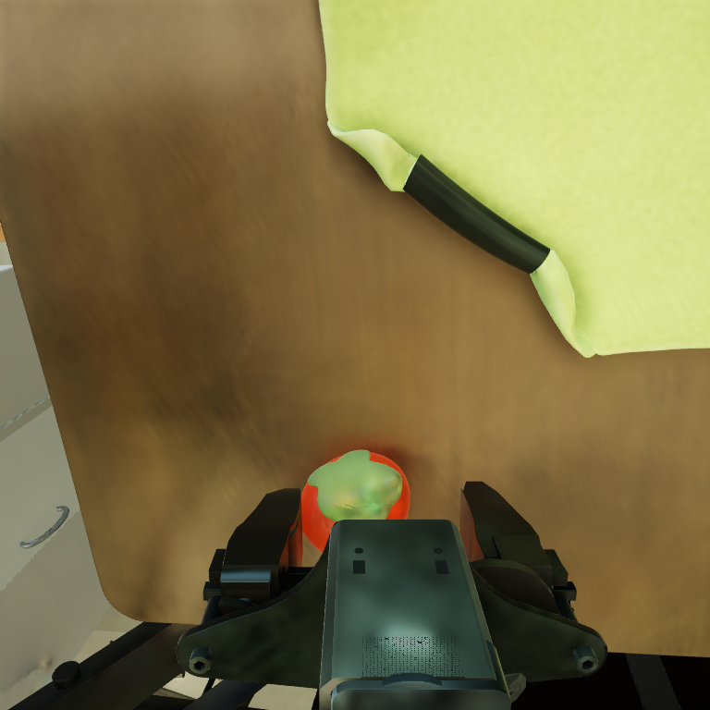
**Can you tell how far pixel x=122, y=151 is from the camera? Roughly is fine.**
19 cm

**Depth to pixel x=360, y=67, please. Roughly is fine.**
17 cm

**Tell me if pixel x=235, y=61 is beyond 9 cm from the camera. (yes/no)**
yes

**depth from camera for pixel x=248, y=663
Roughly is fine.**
14 cm

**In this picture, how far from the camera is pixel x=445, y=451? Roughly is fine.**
22 cm

